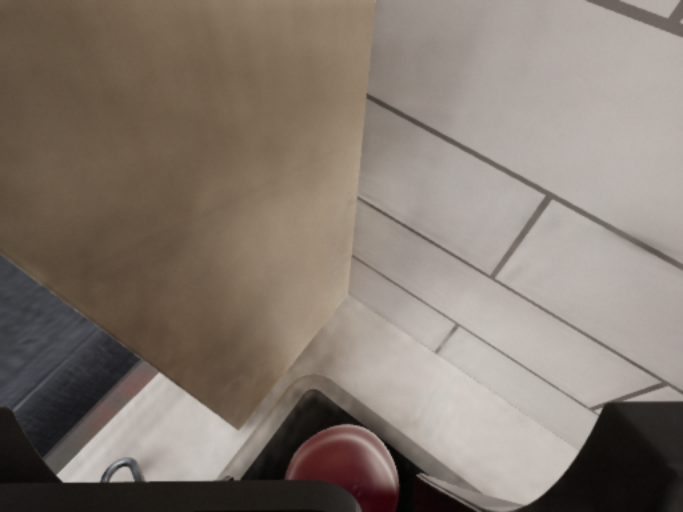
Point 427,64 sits 3.4 inches from the camera.
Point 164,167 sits 2.5 inches from the camera.
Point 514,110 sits 3.2 inches from the camera.
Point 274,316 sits 5.3 inches from the camera.
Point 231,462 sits 6.4 inches from the camera.
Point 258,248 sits 3.9 inches from the camera.
